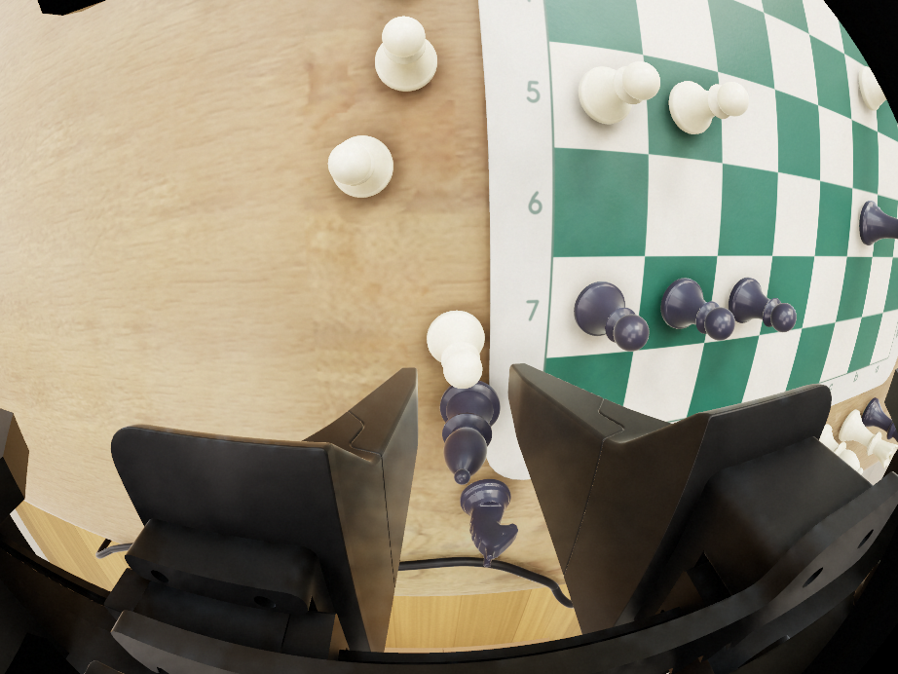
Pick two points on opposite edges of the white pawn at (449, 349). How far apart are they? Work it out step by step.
Real size ~ 1.9 cm
Endpoints: (428, 349), (481, 349)
Size in the image = 481 - 428 = 53 px
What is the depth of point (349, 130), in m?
0.13
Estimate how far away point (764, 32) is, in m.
0.11
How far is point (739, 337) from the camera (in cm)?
14.5
